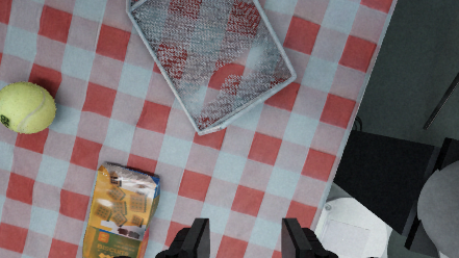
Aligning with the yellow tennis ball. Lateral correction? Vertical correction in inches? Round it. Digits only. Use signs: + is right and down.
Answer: [-11, -3]
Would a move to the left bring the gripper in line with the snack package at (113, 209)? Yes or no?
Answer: Yes.
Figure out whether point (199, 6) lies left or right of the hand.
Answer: left
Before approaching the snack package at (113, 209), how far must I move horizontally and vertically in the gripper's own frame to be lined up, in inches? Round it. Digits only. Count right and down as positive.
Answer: [-7, 3]
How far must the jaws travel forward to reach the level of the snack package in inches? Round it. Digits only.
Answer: 10
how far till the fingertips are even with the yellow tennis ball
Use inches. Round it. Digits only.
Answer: 9
